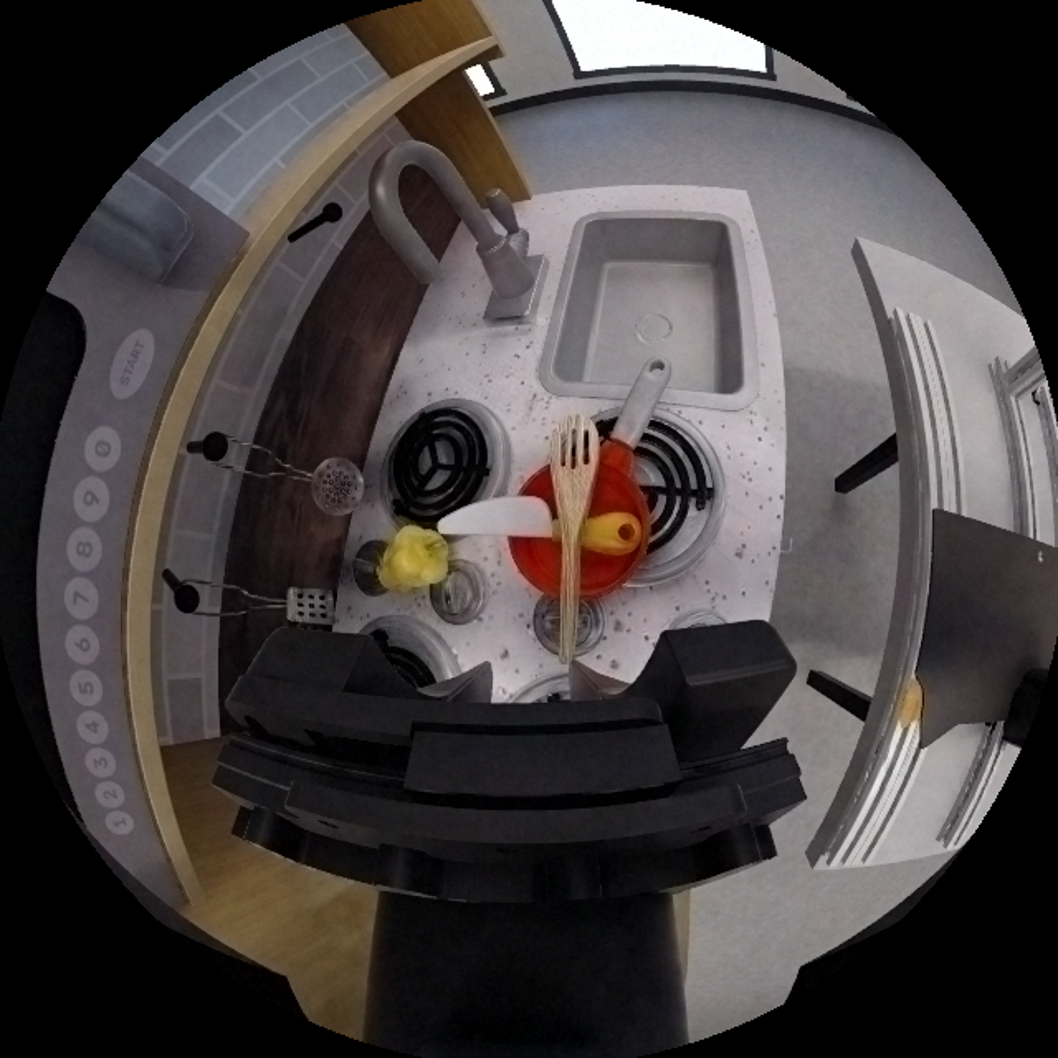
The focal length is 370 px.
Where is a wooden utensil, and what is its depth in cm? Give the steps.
Pixel: (567, 481)
Opposite edges: (575, 413), (575, 637)
Apparent size = 637 - 413 = 224 px
Real size: about 14.0 cm
Distance from the camera = focal length * real size / apparent size = 370 * 14.0 / 224 = 23.1 cm
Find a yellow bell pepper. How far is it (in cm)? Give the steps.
Pixel: (420, 551)
Opposite edges: (413, 524), (413, 586)
Apparent size = 586 - 524 = 62 px
Real size: about 4.8 cm
Distance from the camera = focal length * real size / apparent size = 370 * 4.8 / 62 = 28.6 cm
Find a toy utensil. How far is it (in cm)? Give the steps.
Pixel: (486, 511)
Opposite edges: (453, 512), (558, 520)
Apparent size = sqrt((558 - 453)^2 + (520 - 512)^2) = 105 px
Real size: about 6.9 cm
Distance from the camera = focal length * real size / apparent size = 370 * 6.9 / 105 = 24.3 cm
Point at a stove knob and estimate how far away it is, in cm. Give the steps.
Pixel: (458, 587)
Opposite edges: (453, 570), (453, 614)
Apparent size = 614 - 570 = 44 px
Real size: about 3.4 cm
Distance from the camera = focal length * real size / apparent size = 370 * 3.4 / 44 = 28.6 cm
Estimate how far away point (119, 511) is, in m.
0.067
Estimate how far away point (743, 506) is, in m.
0.232
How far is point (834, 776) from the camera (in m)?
0.553
